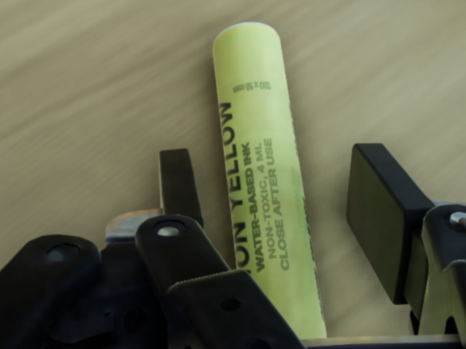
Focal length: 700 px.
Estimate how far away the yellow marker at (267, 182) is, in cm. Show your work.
Real size ≈ 1.7 cm
Opposite edges: (227, 189), (300, 177)
Size in the image = √((300 - 227)² + (189 - 177)²) = 74 px
Depth = focal length · real size / size in the image = 700 · 1.7 / 74 = 16.1 cm
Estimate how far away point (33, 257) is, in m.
0.115
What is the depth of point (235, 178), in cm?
16.5
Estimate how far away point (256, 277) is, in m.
0.151
